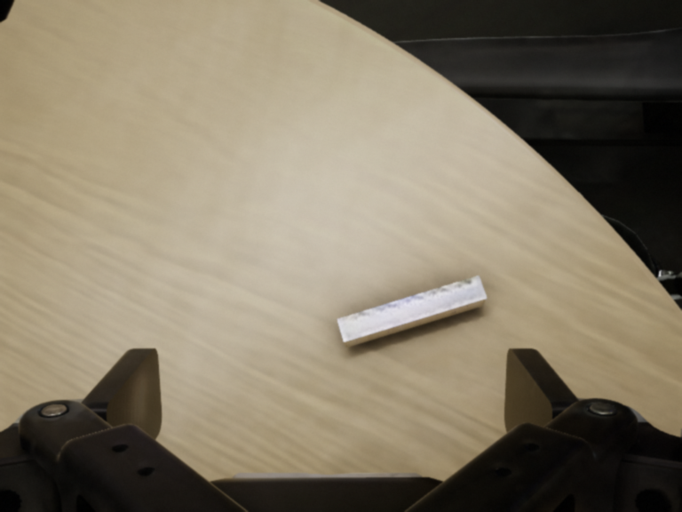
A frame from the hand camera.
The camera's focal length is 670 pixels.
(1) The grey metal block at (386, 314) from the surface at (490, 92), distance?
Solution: 7.8in
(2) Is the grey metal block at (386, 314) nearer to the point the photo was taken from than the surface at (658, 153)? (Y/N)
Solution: Y
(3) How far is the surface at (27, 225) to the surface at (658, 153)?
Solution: 38.3in
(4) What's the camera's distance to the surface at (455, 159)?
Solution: 11.4in
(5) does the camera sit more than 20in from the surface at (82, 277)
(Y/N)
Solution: N
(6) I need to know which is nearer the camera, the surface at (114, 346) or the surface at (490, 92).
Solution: The surface at (114, 346)
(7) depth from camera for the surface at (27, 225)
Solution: 11.8in
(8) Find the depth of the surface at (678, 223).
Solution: 39.5in
